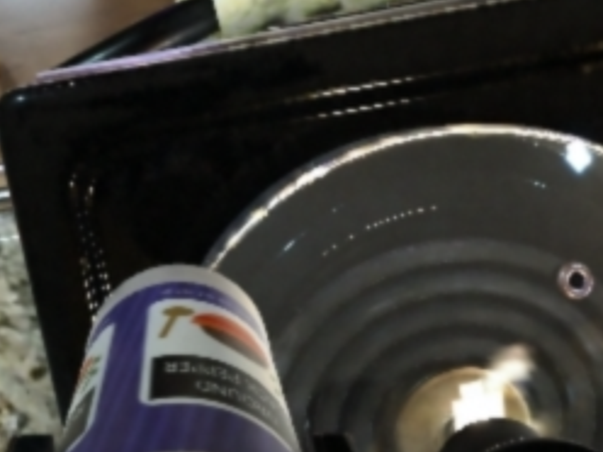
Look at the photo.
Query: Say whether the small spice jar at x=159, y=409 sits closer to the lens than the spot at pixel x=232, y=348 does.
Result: yes
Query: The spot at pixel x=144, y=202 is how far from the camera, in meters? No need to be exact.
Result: 0.23 m
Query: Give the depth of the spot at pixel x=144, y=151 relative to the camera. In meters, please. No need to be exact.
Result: 0.22 m
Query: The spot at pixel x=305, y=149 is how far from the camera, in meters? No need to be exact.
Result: 0.23 m
